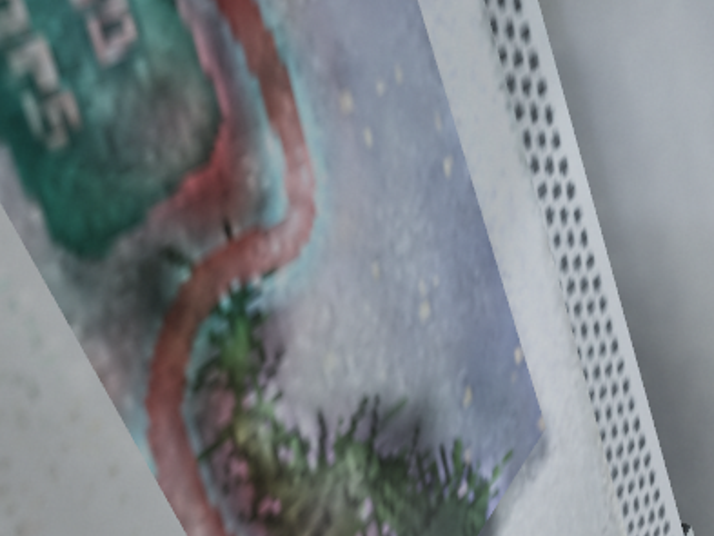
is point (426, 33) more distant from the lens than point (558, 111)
No.
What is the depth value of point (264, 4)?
Approximately 160 mm.
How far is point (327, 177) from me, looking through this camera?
Approximately 172 mm.
